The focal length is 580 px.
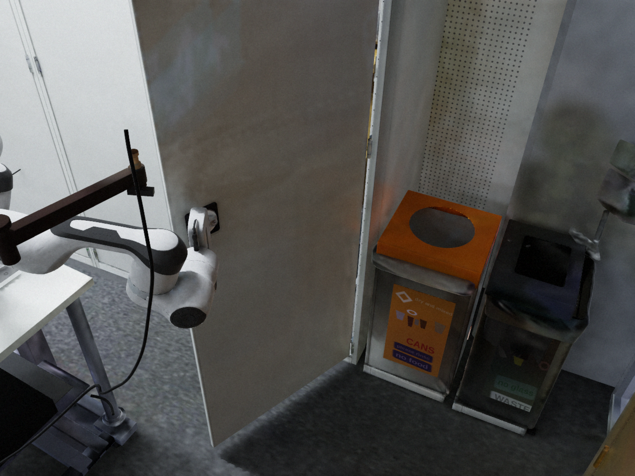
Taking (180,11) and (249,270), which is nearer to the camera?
(180,11)

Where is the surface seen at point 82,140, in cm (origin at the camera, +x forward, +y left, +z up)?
(222.8, 89.8, 37.2)

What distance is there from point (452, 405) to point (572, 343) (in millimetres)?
586

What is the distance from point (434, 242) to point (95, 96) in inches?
51.80

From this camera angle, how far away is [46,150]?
2.361 m

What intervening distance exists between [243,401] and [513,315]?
3.021 feet

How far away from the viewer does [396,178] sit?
204.3 cm

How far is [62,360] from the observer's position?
91.36 inches

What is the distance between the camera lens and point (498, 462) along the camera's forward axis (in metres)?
2.021

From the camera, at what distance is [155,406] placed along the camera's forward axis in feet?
7.111

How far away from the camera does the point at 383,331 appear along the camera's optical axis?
2.122m

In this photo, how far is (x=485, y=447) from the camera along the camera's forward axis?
81.22 inches

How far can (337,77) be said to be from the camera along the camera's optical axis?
146.4 centimetres

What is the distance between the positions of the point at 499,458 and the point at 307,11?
160.7cm

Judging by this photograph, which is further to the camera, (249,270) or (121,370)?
(121,370)

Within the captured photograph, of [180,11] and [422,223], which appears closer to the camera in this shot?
[180,11]

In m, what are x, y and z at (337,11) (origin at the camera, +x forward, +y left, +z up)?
(1.352, -0.046, 0.524)

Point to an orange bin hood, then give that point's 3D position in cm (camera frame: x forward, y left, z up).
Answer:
(450, 262), at (179.9, -40.9, -7.4)

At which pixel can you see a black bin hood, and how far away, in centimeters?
(541,292), 170.5 centimeters

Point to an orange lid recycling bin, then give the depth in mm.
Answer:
(439, 323), 1974 mm
